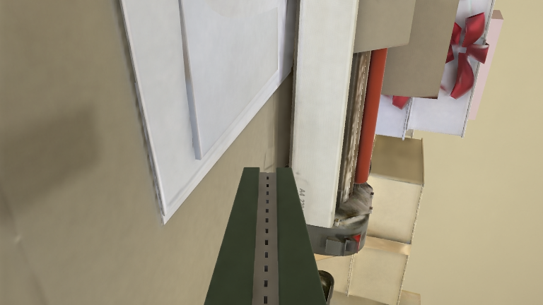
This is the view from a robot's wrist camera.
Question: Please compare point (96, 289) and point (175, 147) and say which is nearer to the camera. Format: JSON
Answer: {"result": "point (96, 289)"}

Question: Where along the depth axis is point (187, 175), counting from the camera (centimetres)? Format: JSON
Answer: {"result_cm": 23.3}

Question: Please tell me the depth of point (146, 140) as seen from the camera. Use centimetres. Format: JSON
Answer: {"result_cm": 19.3}

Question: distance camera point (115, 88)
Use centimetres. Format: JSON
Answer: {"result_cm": 16.7}

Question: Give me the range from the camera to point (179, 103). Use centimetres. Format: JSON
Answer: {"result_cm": 21.0}

